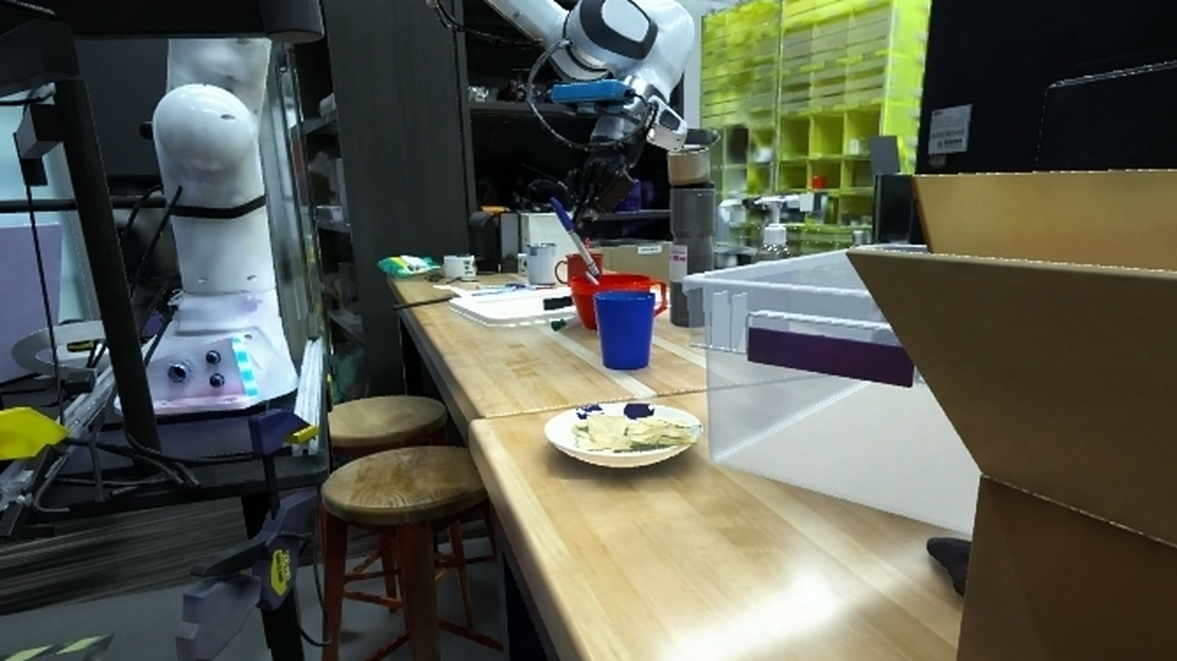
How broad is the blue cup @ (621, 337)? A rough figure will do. 7 cm
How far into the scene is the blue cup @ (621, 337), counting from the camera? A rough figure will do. 90 cm
